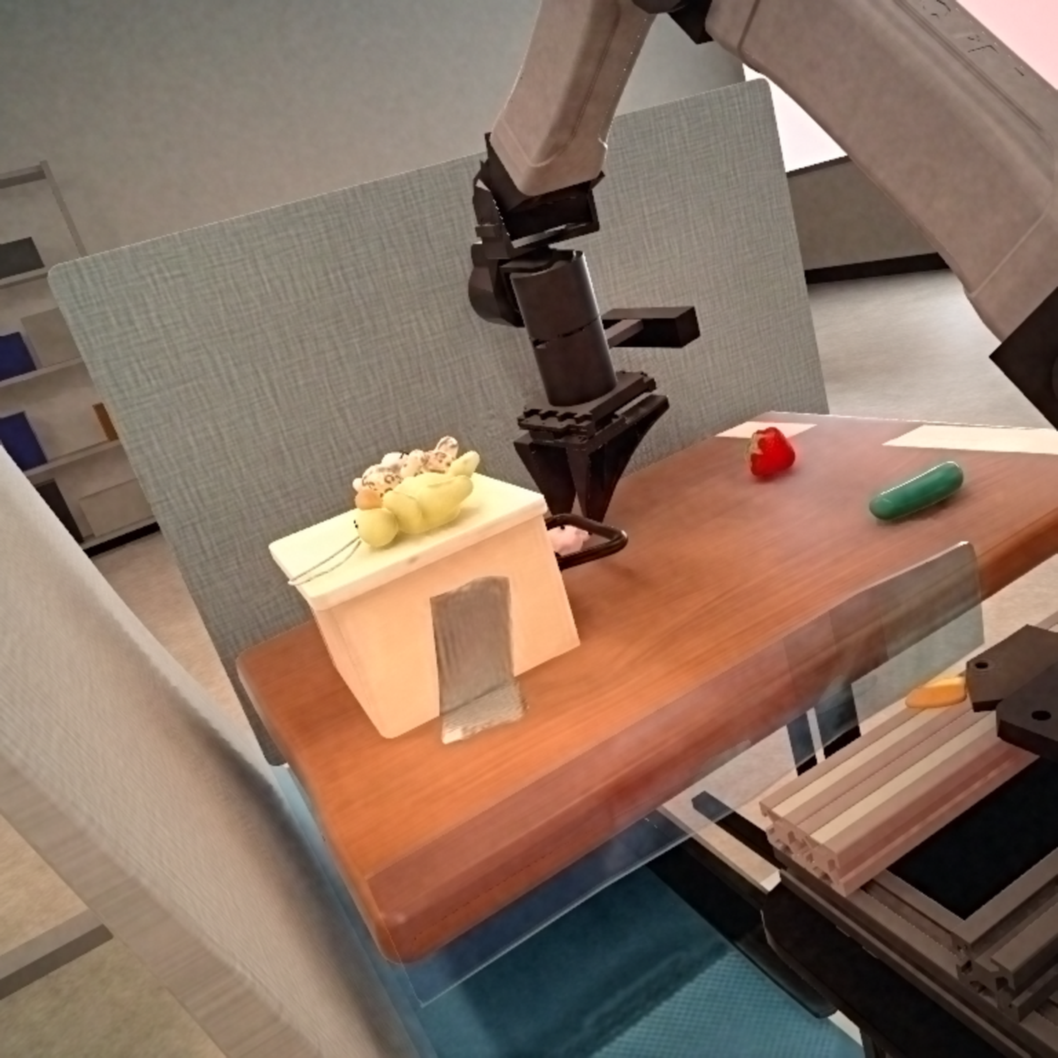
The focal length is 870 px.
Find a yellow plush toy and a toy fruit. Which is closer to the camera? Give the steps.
Yellow plush toy: pixel (412, 509), depth: about 49.4 cm
Toy fruit: pixel (773, 453), depth: about 71.0 cm
Compare the depths: 49.4 < 71.0
Closer to the camera: yellow plush toy
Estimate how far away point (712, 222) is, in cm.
86.0
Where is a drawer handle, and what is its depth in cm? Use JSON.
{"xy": [616, 536], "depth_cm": 56.7}
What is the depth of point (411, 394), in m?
0.748
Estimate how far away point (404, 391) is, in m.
0.745
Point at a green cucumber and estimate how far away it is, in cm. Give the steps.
Position in the image: (945, 473)
Endpoints: (873, 515), (962, 471)
Size in pixels = sqrt((962 - 873)^2 + (515 - 471)^2) = 99 px
Actual size: about 6.7 cm
Depth = focal length * actual size / size in pixels = 870 * 6.7 / 99 = 58.9 cm
